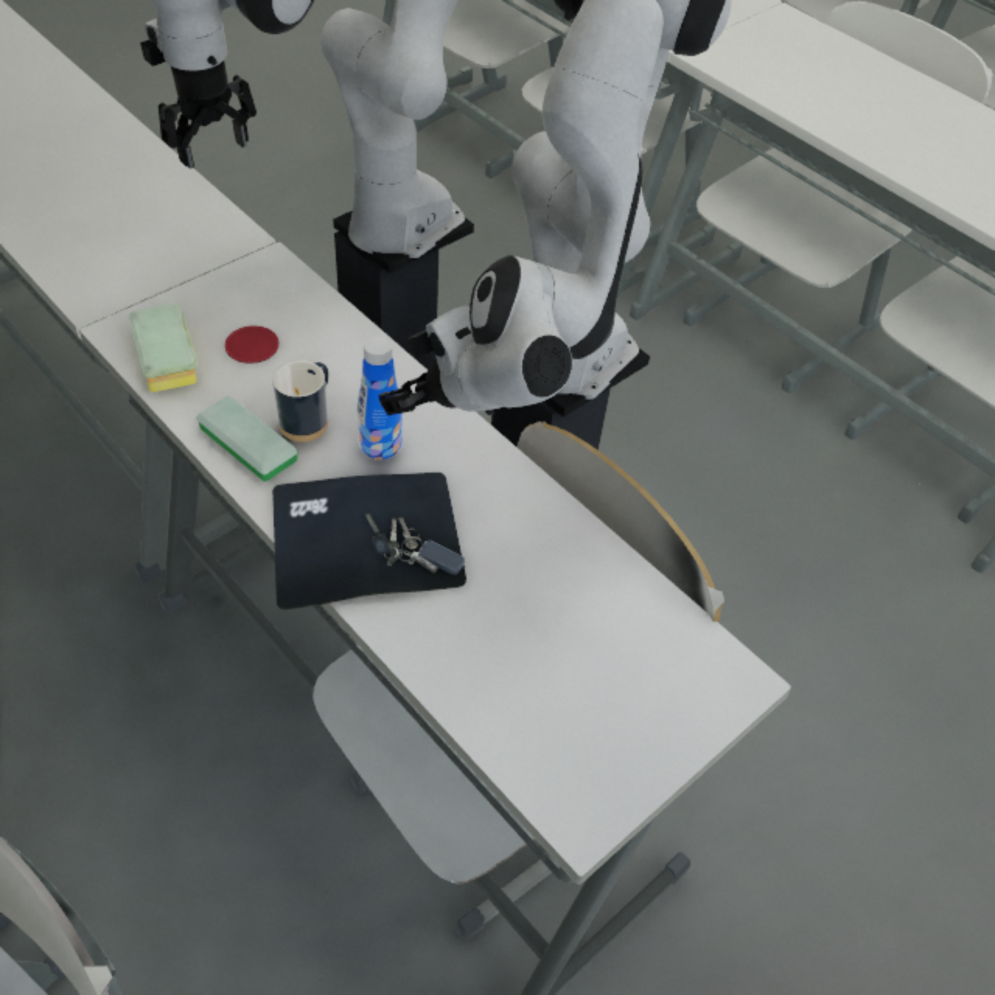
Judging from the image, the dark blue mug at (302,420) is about 0.12 metres long.
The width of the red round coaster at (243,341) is 0.09 metres.
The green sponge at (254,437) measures 0.07 metres across.
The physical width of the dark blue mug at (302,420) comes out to 0.08 metres.
